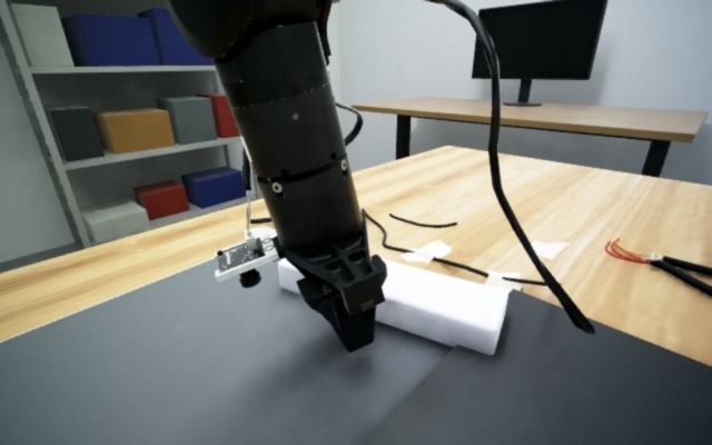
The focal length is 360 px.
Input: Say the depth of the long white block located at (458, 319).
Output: 260 mm.
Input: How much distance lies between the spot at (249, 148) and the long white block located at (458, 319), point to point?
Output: 186 mm.
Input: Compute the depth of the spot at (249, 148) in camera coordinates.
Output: 193 mm.
